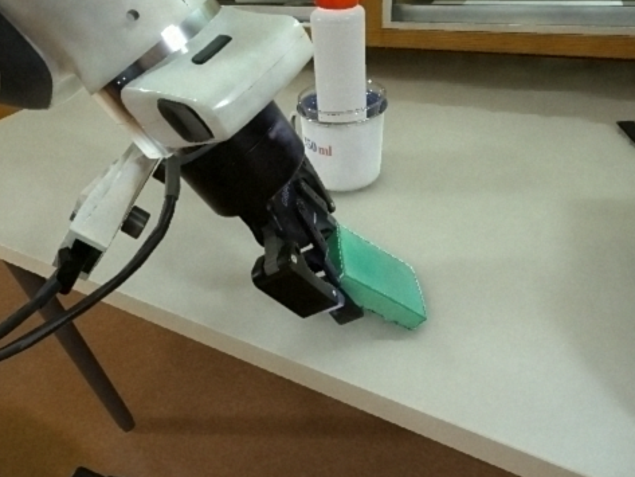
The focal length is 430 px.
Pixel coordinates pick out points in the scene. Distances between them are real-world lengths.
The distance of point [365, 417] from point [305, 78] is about 81.3 cm.
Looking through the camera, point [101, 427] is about 109.3 cm away.
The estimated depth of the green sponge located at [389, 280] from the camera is 33.3 cm.
